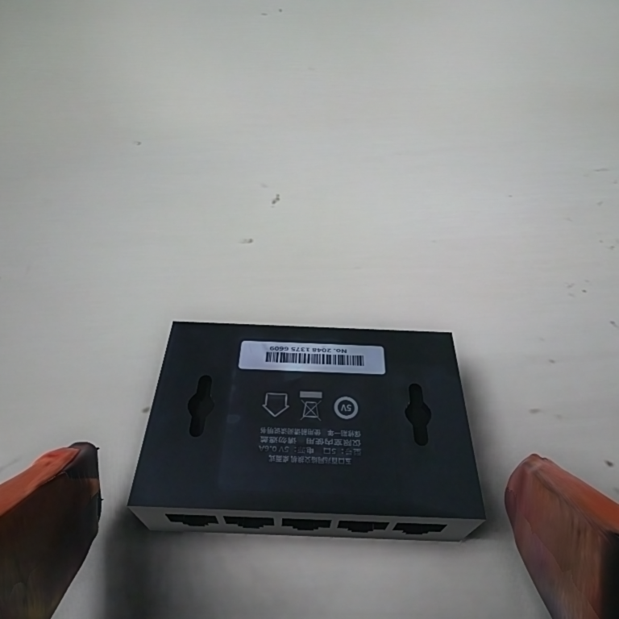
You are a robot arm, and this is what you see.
### alignment move for the black network box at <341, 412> (centimeters)?
0.9 centimetres right, then 1.4 centimetres up

### alignment move for the spot at <408, 41>?
A. 6.2 centimetres right, then 15.4 centimetres up
B. 6.2 centimetres left, then 15.4 centimetres up
C. 6.2 centimetres left, then 15.4 centimetres down
D. 6.2 centimetres right, then 15.4 centimetres down
A.

### alignment move for the spot at <502, 89>?
A. 10.9 centimetres left, then 12.0 centimetres down
B. 10.9 centimetres left, then 12.0 centimetres up
C. 10.9 centimetres right, then 12.0 centimetres up
D. 10.9 centimetres right, then 12.0 centimetres down
C.

### If the gripper moves 2 centimetres in the direction it points, is it still short of the black network box, or not?
A. Yes
B. No
B.

